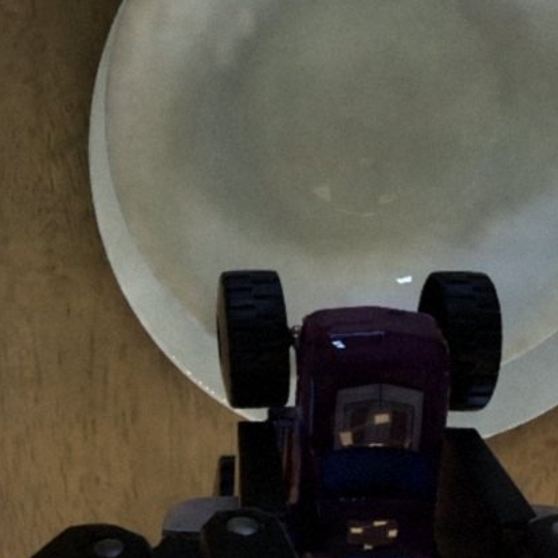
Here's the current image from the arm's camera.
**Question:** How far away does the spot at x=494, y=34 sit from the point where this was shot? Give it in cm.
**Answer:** Its depth is about 23.9 cm.

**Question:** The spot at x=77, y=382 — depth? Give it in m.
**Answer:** Somewhere near 0.270 m.

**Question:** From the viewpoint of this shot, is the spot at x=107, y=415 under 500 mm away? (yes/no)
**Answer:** yes

